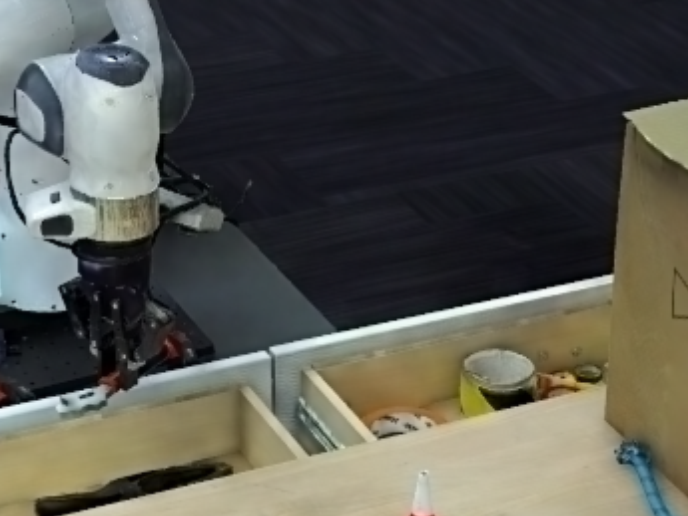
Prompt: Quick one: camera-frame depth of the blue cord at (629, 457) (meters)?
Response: About 2.12 m

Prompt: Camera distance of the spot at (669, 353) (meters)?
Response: About 2.05 m

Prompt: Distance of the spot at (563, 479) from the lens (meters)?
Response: About 2.10 m

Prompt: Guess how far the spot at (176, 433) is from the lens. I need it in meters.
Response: About 2.39 m

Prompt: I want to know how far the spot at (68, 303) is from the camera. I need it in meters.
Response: About 2.23 m

